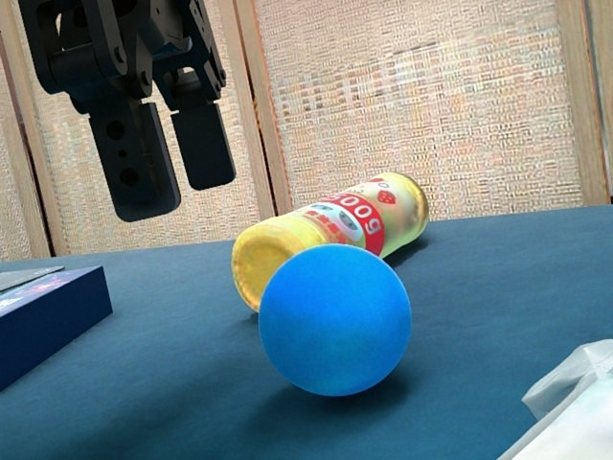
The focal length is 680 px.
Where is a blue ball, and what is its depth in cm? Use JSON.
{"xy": [353, 315], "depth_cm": 25.6}
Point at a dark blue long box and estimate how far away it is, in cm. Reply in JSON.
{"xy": [79, 297], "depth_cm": 48.7}
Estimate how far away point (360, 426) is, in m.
0.254
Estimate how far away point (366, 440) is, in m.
0.243
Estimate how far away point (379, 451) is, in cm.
23.3
